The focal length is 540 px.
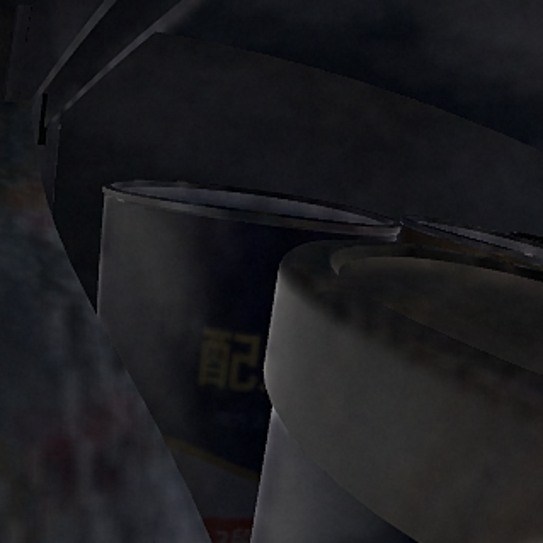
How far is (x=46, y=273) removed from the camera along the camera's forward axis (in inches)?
4.69

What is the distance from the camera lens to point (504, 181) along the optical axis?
47.3 cm

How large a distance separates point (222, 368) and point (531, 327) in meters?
0.12

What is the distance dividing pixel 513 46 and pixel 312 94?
165 millimetres

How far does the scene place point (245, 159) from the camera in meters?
0.33

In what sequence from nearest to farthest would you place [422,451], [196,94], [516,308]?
[422,451], [516,308], [196,94]

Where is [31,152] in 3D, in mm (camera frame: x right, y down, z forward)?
(-70, -37, 147)

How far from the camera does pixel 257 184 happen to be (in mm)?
335

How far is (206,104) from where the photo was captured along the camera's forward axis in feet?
0.99

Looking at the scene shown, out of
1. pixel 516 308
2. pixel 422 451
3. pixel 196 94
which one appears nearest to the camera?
pixel 422 451

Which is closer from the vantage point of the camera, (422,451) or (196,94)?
(422,451)

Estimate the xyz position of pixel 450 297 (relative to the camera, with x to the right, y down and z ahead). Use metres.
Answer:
(0.033, 0.004, 0.097)

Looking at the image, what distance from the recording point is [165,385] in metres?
0.18

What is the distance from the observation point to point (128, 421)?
0.10 meters

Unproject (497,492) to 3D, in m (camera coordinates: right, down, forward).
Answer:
(0.023, 0.021, 0.047)

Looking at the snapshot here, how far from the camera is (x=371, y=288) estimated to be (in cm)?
9.2

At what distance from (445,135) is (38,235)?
0.36 metres

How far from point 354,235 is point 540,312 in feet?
0.29

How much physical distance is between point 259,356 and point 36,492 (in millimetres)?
109

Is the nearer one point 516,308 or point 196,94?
point 516,308

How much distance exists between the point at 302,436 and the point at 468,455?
0.091 feet

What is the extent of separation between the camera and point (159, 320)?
182 mm
